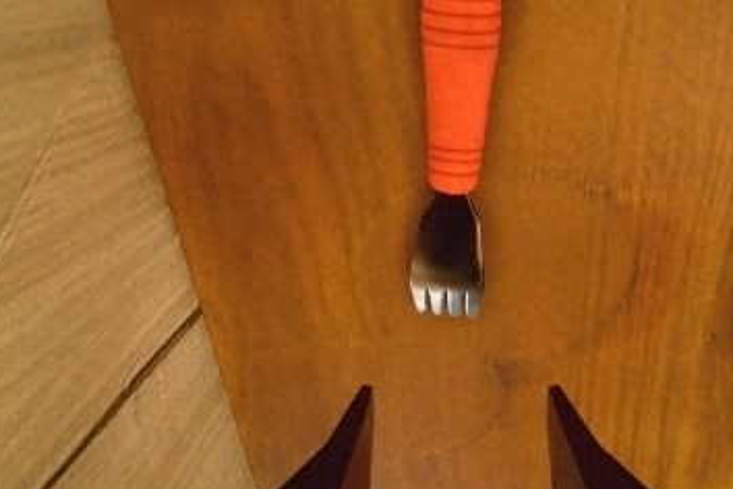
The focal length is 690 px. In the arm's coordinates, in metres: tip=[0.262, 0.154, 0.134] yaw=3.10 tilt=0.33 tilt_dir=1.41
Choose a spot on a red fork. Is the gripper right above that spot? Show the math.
Red fork: at (462, 88)
Where the gripper would land: (466, 242)
Gap right in the image ≈ -0.002 m
Gap up in the image ≈ 0.058 m
Image right, in the arm's axes = (cos(yaw), sin(yaw)) = (cos(3.10), sin(3.10)) = (-0.999, 0.042)
Image up, in the arm's axes = (-sin(yaw), cos(yaw)) = (-0.042, -0.999)
Move = gap right * image right + gap up * image up = -0.002 * (-0.999, 0.042) + 0.058 * (-0.042, -0.999) = (0.000, -0.058) m
Goal = tip + move = (0.262, 0.154) + (0.000, -0.058) = (0.262, 0.096) m
Distance to move = sqrt(0.000^2 + (-0.058)^2) = 0.058 m
Lined up (within 0.02 m)? 0.058 >= 0.02, so no
